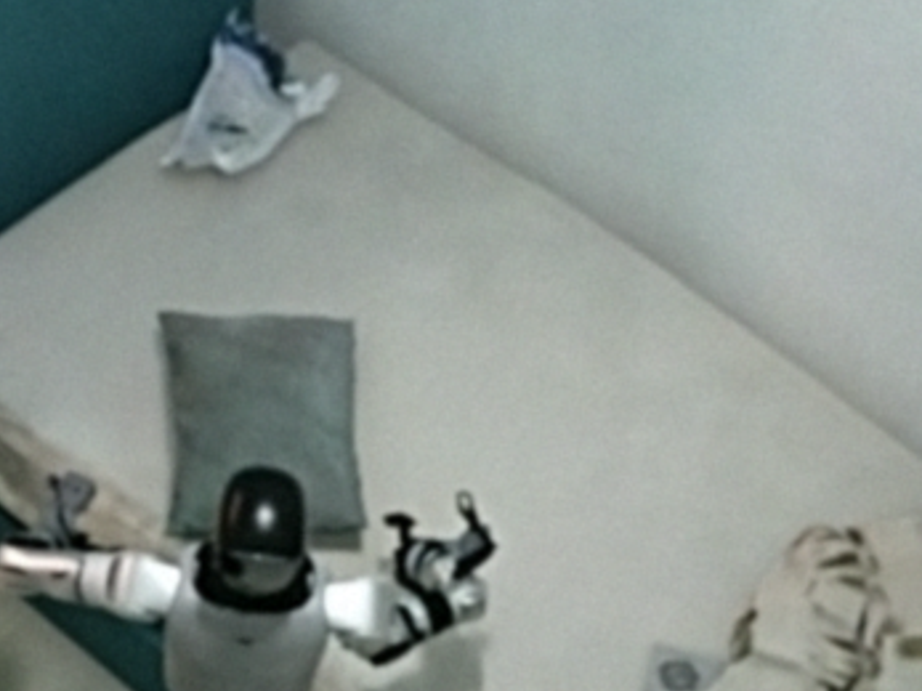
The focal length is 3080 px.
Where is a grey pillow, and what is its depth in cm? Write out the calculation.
Position in the image: (288, 413)
Opposite edges: (175, 425), (353, 420)
Size in the image = √((353 - 175)² + (425 - 420)²) = 178 px
True size ≈ 26.6 cm
Depth = focal length × true size / size in the image = 3080 × 26.6 / 178 = 460.3 cm
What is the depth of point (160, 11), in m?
5.001
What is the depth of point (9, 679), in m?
4.852
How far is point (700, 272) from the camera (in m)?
4.792
